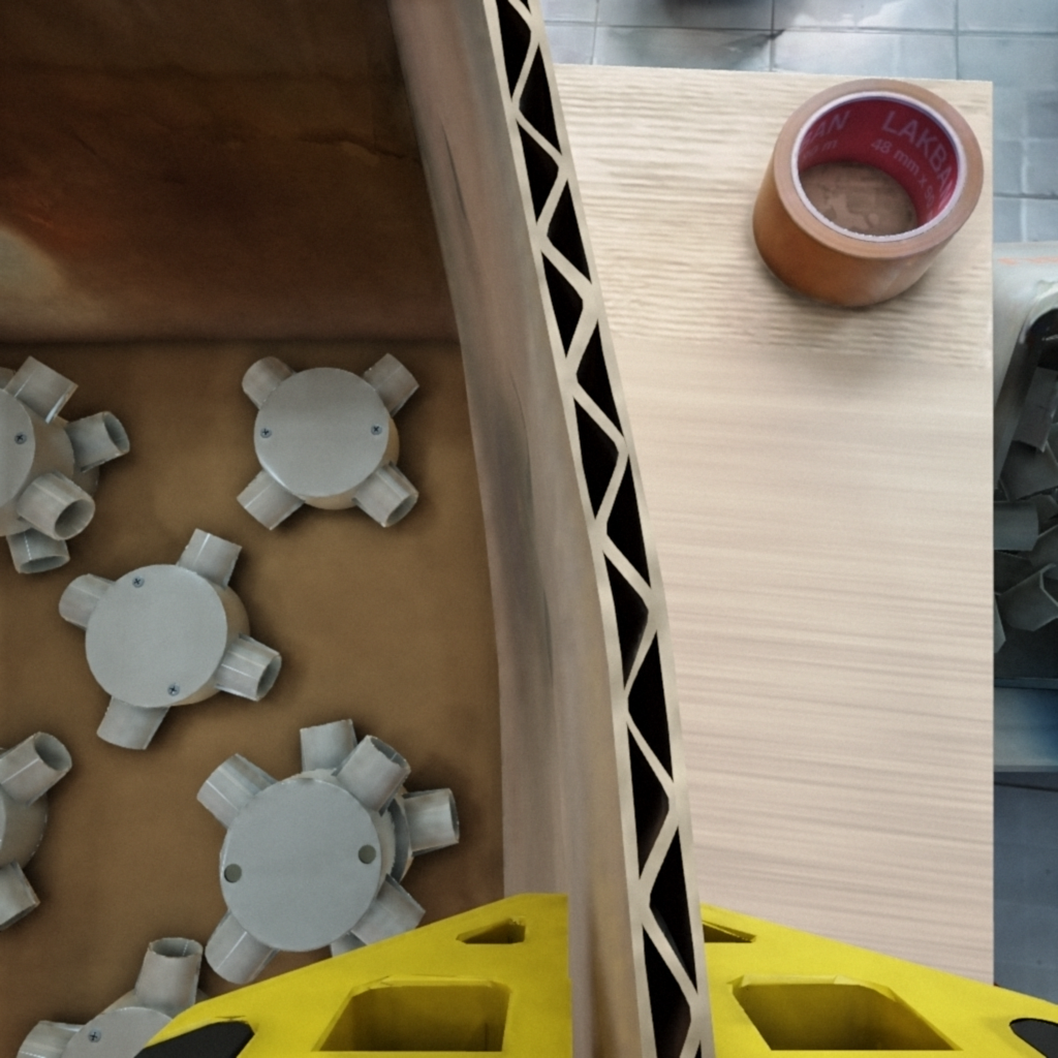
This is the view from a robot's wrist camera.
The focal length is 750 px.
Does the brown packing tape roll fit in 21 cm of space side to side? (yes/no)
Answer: Yes
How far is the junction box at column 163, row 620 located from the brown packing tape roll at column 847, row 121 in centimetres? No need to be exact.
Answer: 41 cm or so.
